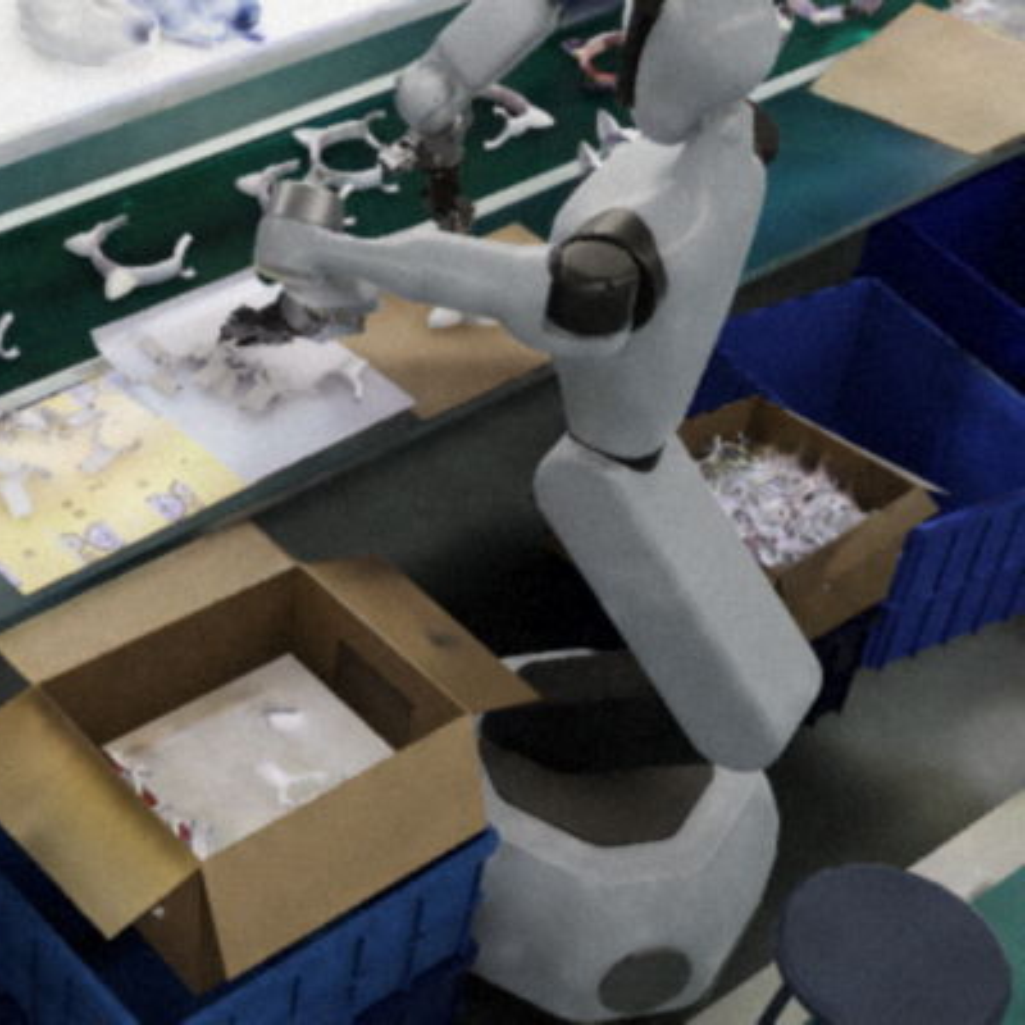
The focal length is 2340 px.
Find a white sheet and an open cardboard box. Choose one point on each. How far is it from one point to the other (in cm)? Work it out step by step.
White sheet: pixel (278, 444), depth ≈ 322.0 cm
Open cardboard box: pixel (362, 680), depth ≈ 305.0 cm
Gap in the image plane ≈ 32.9 cm
Depth gap = 322.0 - 305.0 = 17.0 cm
Straight-line distance = √(gap in the image plane² + depth gap²) = √(32.9² + 17.0²) = 37.0 cm
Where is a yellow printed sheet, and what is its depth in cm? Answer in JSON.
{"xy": [149, 477], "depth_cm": 315.0}
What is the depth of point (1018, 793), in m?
3.801
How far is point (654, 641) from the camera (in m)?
3.096
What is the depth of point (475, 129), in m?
3.897
